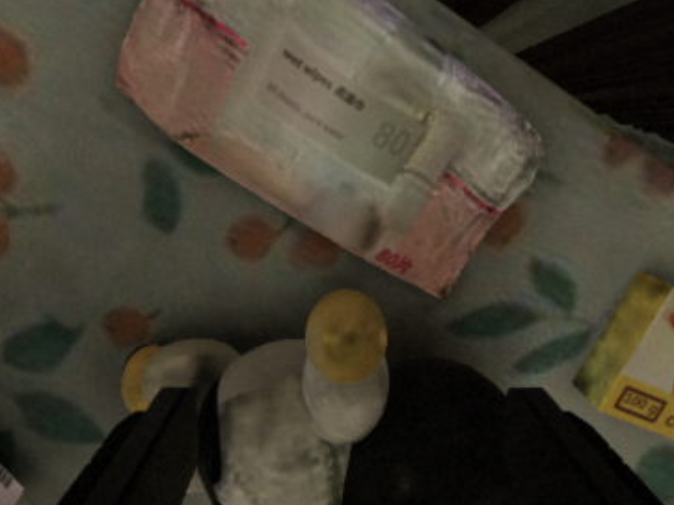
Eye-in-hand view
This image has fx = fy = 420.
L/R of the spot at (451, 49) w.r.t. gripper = Right.
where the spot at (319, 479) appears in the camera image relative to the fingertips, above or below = Below.
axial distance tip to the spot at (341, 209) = 8 cm.
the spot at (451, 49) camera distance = 18 cm.
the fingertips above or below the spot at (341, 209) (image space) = Below.
